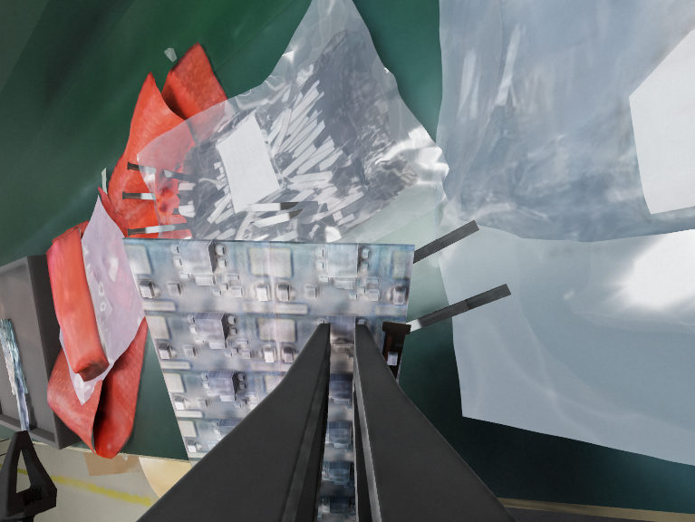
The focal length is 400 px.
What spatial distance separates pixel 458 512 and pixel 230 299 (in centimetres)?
7.7

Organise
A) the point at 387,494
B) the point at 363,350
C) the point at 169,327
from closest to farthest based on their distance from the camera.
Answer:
the point at 387,494 → the point at 363,350 → the point at 169,327

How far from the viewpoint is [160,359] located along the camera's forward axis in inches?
4.70

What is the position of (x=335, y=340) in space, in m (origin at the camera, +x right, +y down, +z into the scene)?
(-0.003, 0.022, 0.111)

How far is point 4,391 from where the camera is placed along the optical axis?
31.45 inches

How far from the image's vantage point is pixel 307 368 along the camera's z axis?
8.3 cm

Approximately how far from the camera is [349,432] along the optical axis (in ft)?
0.43

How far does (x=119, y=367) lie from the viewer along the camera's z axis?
512mm

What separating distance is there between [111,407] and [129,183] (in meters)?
0.32

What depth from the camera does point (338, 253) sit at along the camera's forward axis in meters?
0.10

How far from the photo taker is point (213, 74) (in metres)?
0.34

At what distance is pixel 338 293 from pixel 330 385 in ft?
0.11

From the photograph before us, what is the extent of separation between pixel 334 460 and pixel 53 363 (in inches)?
24.97

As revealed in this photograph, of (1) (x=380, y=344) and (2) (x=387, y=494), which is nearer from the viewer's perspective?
(2) (x=387, y=494)

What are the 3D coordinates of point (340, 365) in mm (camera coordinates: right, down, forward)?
(-2, 31, 120)

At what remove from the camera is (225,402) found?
129 mm

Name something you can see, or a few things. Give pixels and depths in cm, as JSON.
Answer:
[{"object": "flat cable", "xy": [459, 235], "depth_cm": 21.4}, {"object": "large red sheet", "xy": [116, 407], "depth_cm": 52.9}]

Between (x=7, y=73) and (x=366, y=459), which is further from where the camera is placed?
(x=7, y=73)
